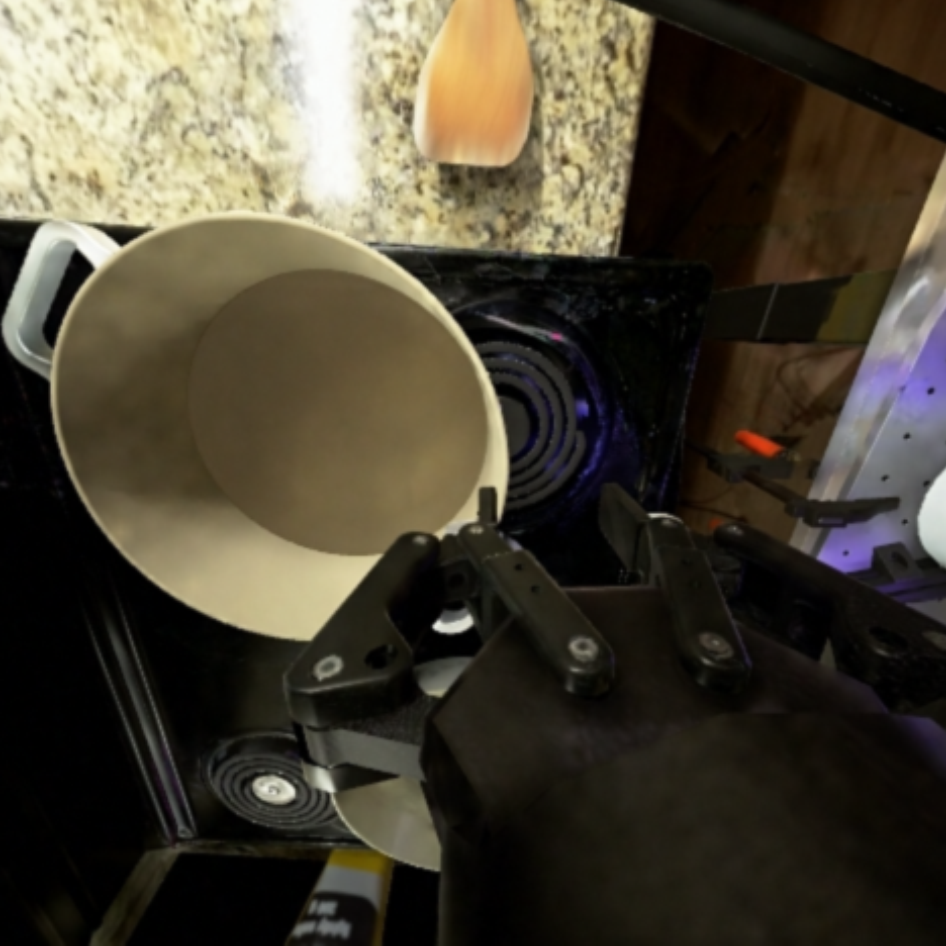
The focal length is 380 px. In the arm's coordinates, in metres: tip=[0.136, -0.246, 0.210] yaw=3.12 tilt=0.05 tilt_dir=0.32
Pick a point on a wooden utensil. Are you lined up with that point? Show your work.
Wooden utensil: pixel (469, 116)
Going straight down, the gripper lands at: (521, 422)
Offset right in the image ≈ -0.040 m
Offset up in the image ≈ 0.223 m
Image right, in the arm's axes = (cos(yaw), sin(yaw)) = (cos(3.12), sin(3.12)) = (-1.000, 0.022)
Image up, in the arm's axes = (-sin(yaw), cos(yaw)) = (-0.022, -1.000)
Move = offset right · image right + offset up · image up = -0.040 · (-1.000, 0.022) + 0.223 · (-0.022, -1.000) = (0.035, -0.224) m
Target = tip + move = (0.136, -0.246) + (0.035, -0.224) = (0.171, -0.470) m
Distance to move = √(0.035² + (-0.224)²) = 0.227 m
Lined up (within 0.02 m)? 0.227 ≥ 0.02, so no
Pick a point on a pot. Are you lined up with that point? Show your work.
Pot: pixel (265, 403)
Going straight down, the gripper lands at: (521, 422)
Offset right in the image ≈ -0.193 m
Offset up in the image ≈ 0.024 m
Image right, in the arm's axes = (cos(yaw), sin(yaw)) = (cos(3.12), sin(3.12)) = (-1.000, 0.022)
Image up, in the arm's axes = (-sin(yaw), cos(yaw)) = (-0.022, -1.000)
Move = offset right · image right + offset up · image up = -0.193 · (-1.000, 0.022) + 0.024 · (-0.022, -1.000) = (0.192, -0.028) m
Target = tip + move = (0.136, -0.246) + (0.192, -0.028) = (0.328, -0.274) m
Distance to move = √(0.192² + (-0.028)²) = 0.194 m
Lined up (within 0.02 m)? 0.194 ≥ 0.02, so no
